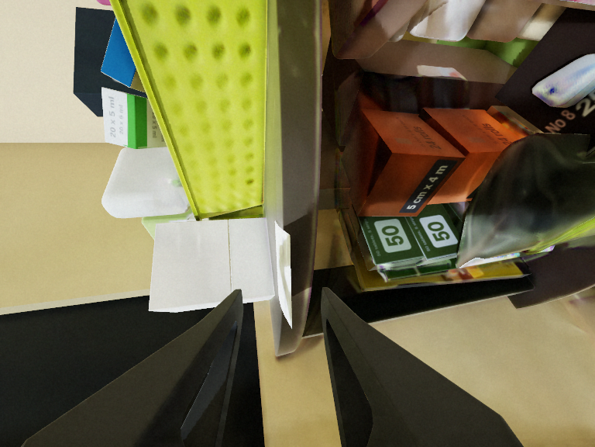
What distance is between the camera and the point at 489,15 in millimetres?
196

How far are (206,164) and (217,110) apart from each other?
0.152 ft

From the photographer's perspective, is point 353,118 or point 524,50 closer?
point 353,118

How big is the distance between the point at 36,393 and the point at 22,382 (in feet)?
0.064

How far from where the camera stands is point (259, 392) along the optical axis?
24.8cm

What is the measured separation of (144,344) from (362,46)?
0.383 m

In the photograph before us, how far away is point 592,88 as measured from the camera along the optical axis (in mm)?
184

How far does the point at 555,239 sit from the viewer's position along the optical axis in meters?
0.217

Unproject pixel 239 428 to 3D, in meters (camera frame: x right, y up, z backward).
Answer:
(-0.059, -0.209, -0.229)

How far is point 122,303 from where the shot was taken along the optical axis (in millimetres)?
281

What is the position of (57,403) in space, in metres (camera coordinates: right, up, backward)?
(-0.238, -0.178, -0.222)

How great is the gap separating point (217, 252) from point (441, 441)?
19.5 cm

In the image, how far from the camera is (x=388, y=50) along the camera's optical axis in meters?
0.265

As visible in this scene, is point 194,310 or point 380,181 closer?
point 380,181

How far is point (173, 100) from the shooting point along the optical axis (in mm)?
140

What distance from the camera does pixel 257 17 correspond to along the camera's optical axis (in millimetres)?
119

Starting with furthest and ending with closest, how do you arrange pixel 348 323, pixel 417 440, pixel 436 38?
pixel 436 38 → pixel 348 323 → pixel 417 440

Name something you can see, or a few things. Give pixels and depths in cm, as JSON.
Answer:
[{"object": "black plastic bag", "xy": [510, 220], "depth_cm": 20.9}, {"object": "orange box", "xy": [391, 156], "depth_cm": 19.5}, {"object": "white carton", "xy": [180, 268], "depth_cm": 19.5}]
